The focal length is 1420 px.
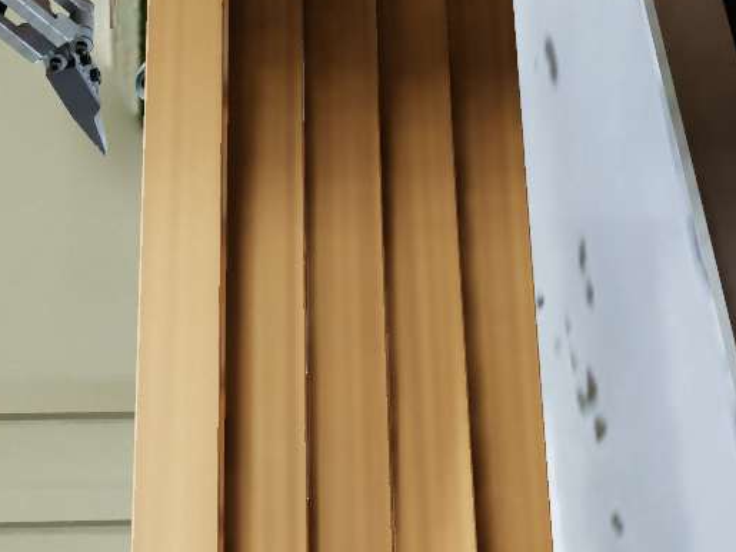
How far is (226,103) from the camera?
21.0 cm

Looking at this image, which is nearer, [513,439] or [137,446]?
[137,446]

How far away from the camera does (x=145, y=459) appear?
0.610ft

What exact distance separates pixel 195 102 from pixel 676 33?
0.395ft

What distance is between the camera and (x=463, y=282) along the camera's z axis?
21.5 centimetres

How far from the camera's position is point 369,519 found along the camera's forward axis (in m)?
0.195

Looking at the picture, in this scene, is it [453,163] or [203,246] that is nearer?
[203,246]

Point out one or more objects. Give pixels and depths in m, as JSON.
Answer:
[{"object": "tan board", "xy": [263, 529], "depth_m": 0.190}]

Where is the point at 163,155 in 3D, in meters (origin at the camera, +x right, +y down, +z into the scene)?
(-0.029, -0.017, 0.198)

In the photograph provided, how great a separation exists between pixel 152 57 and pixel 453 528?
0.258 feet

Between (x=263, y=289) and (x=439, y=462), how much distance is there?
0.034m

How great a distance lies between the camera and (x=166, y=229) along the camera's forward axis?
195mm

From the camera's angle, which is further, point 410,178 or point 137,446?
point 410,178

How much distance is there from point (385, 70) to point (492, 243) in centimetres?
3.2

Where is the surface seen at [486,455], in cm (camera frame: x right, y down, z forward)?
(1.7, 2.6, 20.7)

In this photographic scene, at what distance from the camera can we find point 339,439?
19.8 centimetres

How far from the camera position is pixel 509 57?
228 millimetres

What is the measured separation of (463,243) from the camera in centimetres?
21.7
